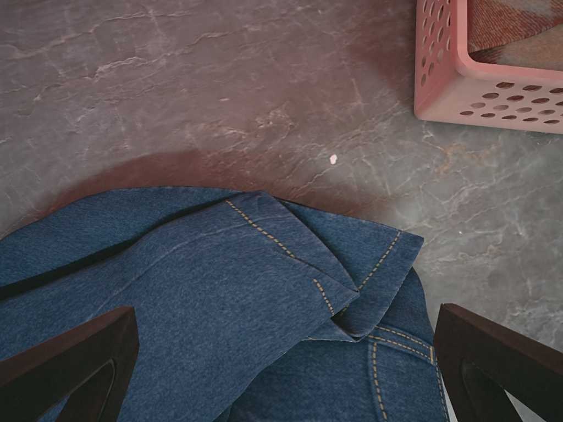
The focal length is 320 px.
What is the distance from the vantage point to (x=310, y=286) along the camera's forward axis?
186 millimetres

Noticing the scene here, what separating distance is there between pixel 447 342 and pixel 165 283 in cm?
15.1

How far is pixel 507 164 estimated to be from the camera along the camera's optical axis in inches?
10.02

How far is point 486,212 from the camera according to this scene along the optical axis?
0.25m

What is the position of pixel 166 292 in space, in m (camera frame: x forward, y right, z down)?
(0.185, -0.066, 0.047)

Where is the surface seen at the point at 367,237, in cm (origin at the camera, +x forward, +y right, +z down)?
(19.5, 5.2, 1.6)

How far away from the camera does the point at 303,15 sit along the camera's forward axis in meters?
0.27

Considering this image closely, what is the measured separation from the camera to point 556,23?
23.0cm

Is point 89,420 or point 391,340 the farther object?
point 391,340

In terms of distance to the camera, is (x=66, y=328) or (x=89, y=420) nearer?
(x=89, y=420)

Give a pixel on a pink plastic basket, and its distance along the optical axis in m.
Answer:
[437,80], 0.211 m

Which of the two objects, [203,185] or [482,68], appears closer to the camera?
[482,68]

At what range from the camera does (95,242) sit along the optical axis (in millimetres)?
202

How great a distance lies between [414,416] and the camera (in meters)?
0.18

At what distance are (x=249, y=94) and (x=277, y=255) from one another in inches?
5.50

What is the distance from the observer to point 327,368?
0.19m

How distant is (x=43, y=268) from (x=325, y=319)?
0.566ft

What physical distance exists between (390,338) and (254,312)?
8.1 centimetres
